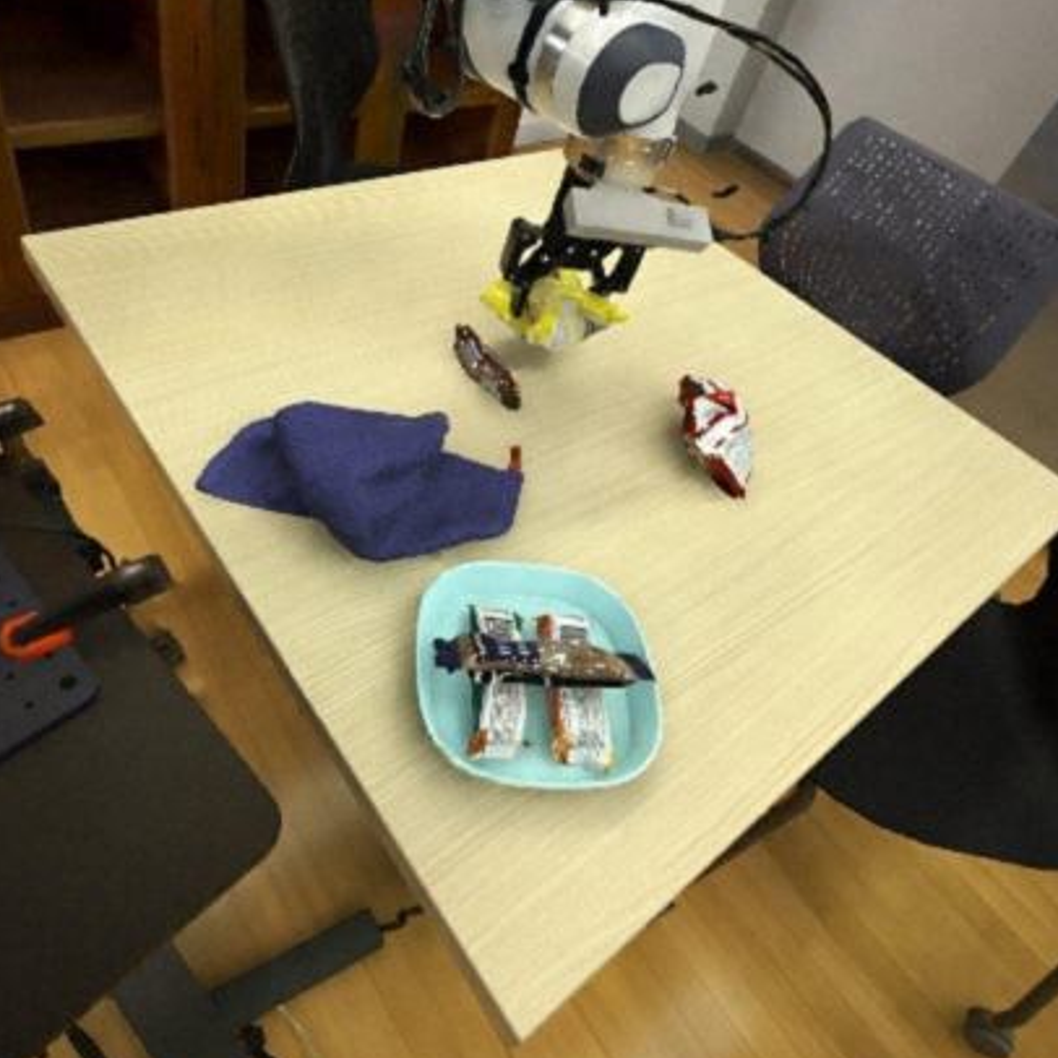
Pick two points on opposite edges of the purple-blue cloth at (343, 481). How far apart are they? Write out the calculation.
Real span ≈ 28.9 cm
Edge pixels: (203, 470), (518, 496)
Span in the image = √((518 - 203)² + (496 - 470)²) = 316 px
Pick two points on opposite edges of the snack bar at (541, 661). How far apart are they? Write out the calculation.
Real span ≈ 16.4 cm
Edge pixels: (432, 657), (646, 665)
Span in the image = √((646 - 432)² + (665 - 657)²) = 214 px
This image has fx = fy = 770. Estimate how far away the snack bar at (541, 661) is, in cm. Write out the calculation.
Depth = focal length × real span / span in the image = 770 × 16.4 / 214 = 59.0 cm
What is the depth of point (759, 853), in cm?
126.4
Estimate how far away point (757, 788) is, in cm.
58.0
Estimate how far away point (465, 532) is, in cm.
67.7
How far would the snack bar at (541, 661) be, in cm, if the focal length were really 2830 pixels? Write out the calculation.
Depth = focal length × real span / span in the image = 2830 × 16.4 / 214 = 216.9 cm
